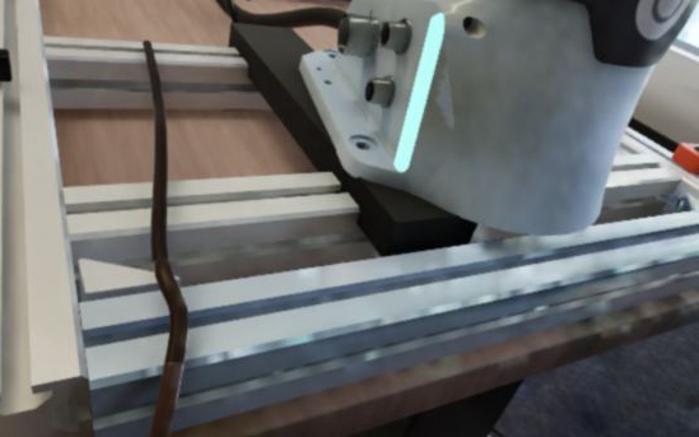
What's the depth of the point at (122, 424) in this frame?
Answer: 0.176 m
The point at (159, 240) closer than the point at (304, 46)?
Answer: yes
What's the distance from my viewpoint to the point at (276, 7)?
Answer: 0.698 m
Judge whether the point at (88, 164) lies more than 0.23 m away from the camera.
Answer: yes
